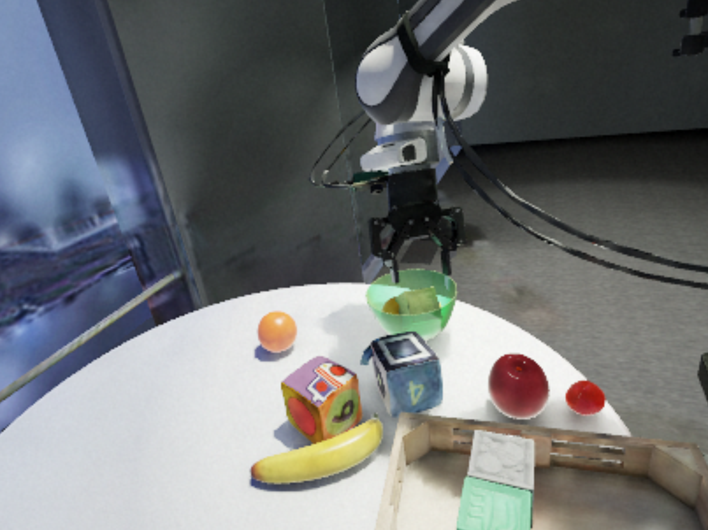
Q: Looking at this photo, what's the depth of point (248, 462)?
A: That's 59 cm.
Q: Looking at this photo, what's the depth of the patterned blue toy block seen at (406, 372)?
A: That's 61 cm.
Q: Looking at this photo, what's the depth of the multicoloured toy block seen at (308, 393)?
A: That's 58 cm.
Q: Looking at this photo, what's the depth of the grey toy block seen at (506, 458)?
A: That's 43 cm.
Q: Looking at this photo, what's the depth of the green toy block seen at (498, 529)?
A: That's 37 cm.
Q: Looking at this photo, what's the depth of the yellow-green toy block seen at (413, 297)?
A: That's 74 cm.
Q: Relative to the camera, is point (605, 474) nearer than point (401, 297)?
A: Yes.
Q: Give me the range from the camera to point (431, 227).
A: I'd say 69 cm.
